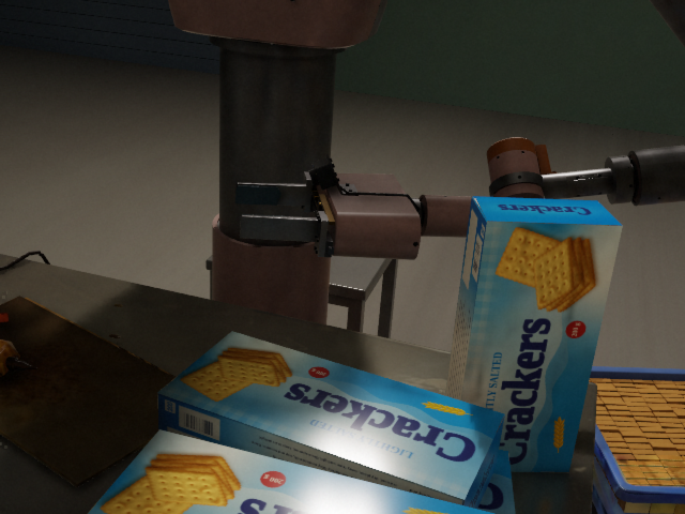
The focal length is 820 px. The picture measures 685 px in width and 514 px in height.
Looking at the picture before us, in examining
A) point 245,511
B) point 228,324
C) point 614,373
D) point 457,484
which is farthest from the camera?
point 614,373

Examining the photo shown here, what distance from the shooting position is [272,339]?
0.938 m

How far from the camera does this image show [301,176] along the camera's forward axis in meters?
1.107

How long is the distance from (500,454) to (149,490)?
0.297m

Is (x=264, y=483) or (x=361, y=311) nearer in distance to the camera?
(x=264, y=483)

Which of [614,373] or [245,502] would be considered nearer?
[245,502]

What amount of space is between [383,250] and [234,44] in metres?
0.392

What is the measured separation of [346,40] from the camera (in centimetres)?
99.3

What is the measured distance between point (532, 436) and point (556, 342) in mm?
98

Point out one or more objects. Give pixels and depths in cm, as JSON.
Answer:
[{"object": "cracker box", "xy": [532, 357], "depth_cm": 69.9}]

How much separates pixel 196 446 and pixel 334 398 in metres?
0.117

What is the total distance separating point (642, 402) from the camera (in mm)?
1736

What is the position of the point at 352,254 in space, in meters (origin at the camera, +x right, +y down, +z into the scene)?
(0.010, -0.003, 0.787)

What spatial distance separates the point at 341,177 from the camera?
0.873 meters

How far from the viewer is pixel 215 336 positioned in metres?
0.936

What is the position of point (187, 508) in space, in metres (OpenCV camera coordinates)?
(-0.098, 0.158, 0.518)

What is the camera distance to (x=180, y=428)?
63.2cm

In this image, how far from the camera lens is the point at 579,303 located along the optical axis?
68.0cm
